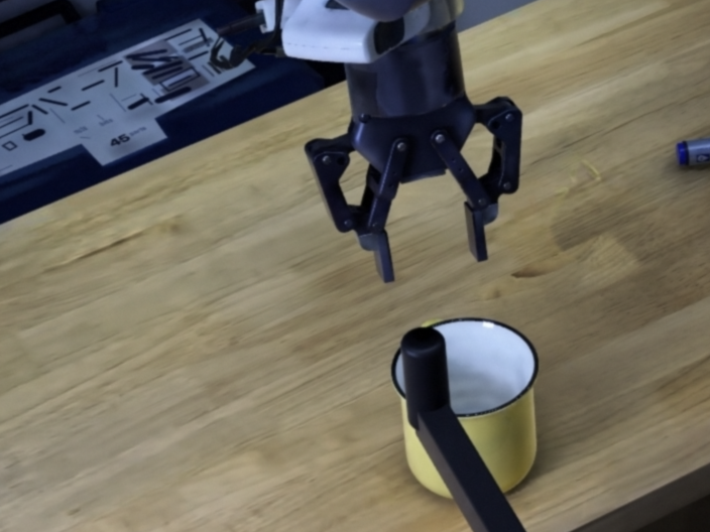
the surface at 250,315 depth value (feet) ... 7.2
the surface at 4,52 ↔ the blue marker at 704,154 distance (feet) ... 2.7
distant one of the surface at 695,86, the surface at 4,52 ... surface at 4,52
camera-to-blue marker at 704,154 distance (feet) ... 7.4
